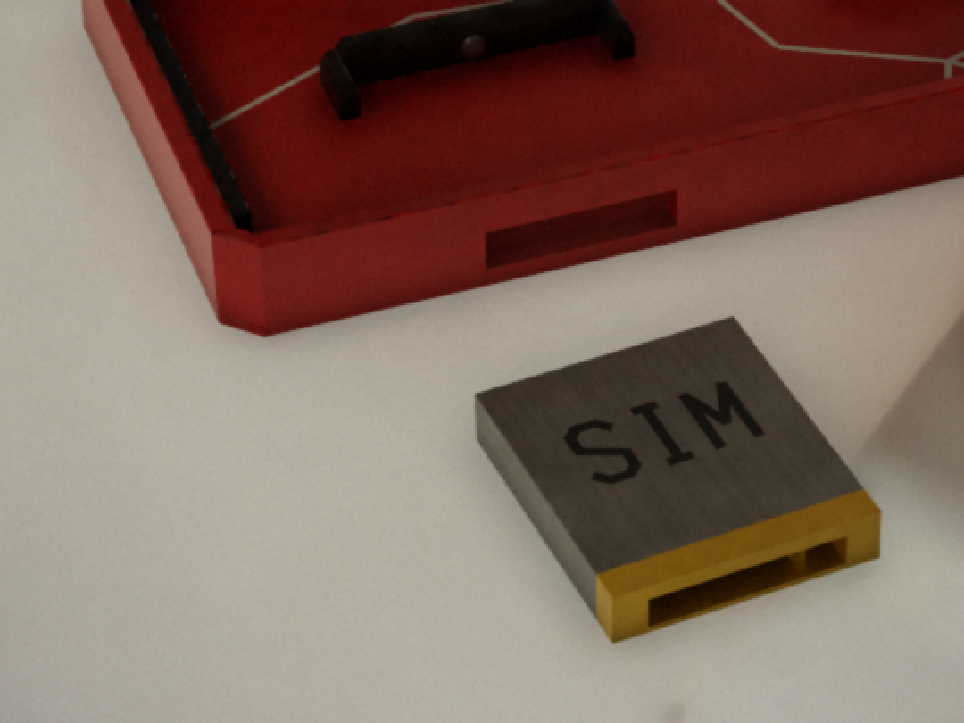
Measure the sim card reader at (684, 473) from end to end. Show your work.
Real span ≈ 3.9 cm
Endpoints: (532, 522), (819, 430)
Span in the image = sqrt((819 - 532)^2 + (522 - 430)^2) = 301 px
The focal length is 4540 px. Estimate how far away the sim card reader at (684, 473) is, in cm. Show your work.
Distance from the camera = focal length * real span / span in the image = 4540 * 3.9 / 301 = 58.8 cm
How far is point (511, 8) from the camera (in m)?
0.663
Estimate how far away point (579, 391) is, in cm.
59.8
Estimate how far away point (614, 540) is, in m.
0.575
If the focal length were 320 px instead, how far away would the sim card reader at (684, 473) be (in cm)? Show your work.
Distance from the camera = focal length * real span / span in the image = 320 * 3.9 / 301 = 4.1 cm
